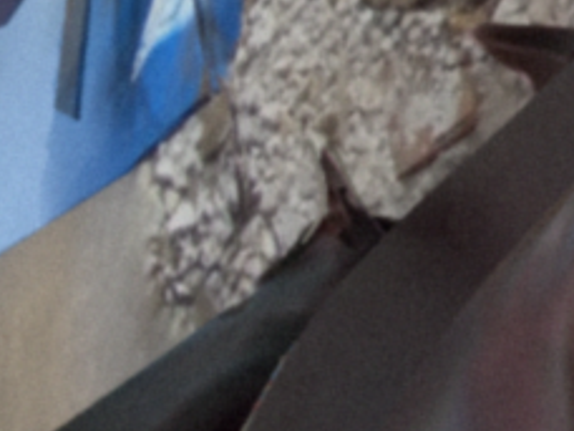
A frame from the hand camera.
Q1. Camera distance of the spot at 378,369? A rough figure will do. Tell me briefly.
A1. About 11cm.

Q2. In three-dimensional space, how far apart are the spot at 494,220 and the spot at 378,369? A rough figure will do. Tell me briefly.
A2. 3cm

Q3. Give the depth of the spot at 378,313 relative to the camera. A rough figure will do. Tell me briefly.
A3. Roughly 11cm from the viewpoint.

